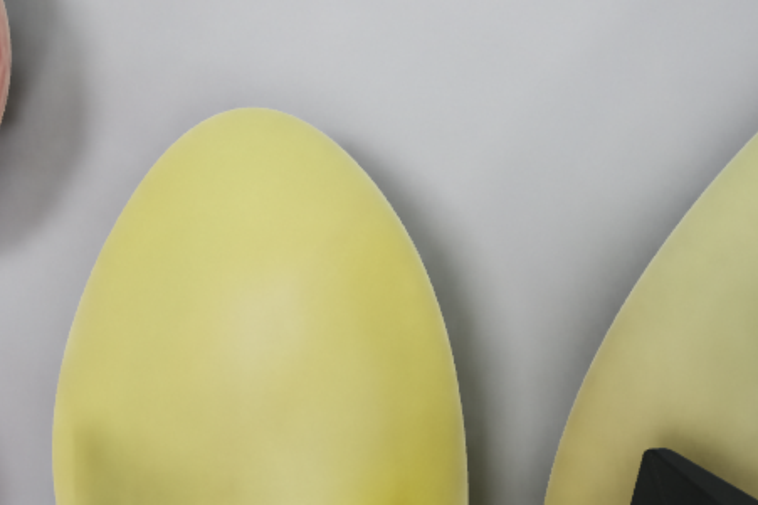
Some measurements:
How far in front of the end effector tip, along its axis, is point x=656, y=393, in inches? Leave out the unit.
0.6
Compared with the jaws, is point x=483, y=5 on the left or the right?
right
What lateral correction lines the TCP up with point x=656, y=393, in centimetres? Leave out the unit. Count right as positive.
5.6
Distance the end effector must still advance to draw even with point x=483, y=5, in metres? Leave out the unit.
0.084
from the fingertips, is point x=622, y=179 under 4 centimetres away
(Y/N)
N
